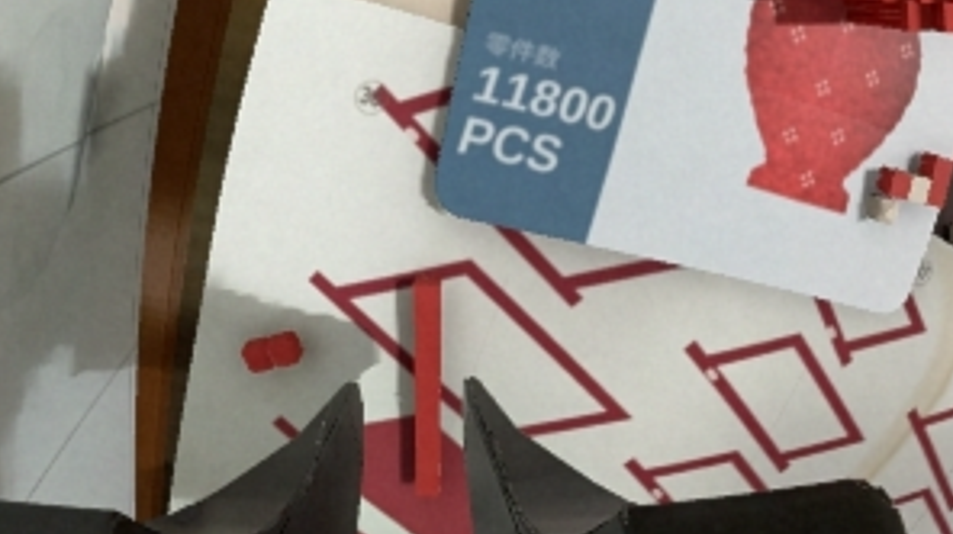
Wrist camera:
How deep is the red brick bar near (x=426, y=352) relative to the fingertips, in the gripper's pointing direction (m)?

0.023 m

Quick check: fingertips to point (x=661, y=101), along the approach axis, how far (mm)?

52 mm

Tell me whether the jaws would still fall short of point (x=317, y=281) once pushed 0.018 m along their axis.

yes

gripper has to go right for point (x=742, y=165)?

yes

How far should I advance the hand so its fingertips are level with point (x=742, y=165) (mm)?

44 mm

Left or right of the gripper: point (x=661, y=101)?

right

